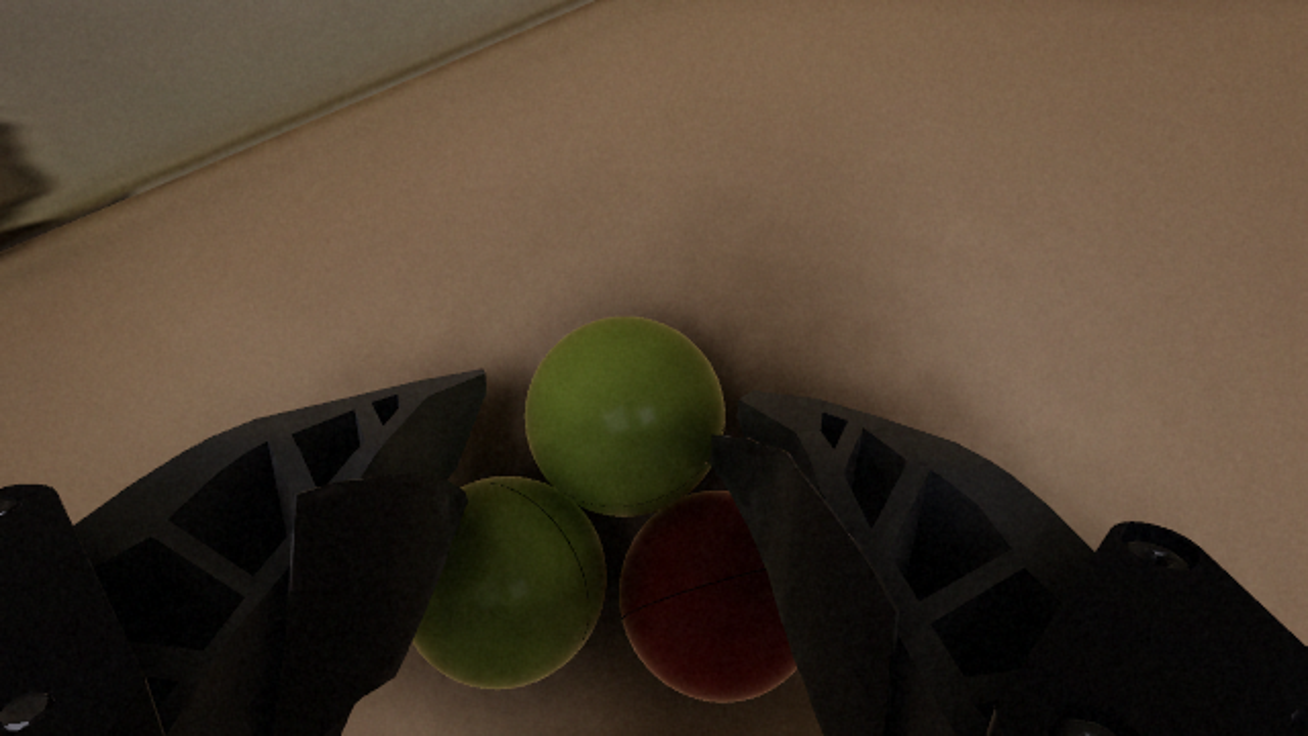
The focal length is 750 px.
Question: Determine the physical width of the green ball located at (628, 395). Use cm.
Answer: 3.2 centimeters

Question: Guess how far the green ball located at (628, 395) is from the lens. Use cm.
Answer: 11.3 centimeters

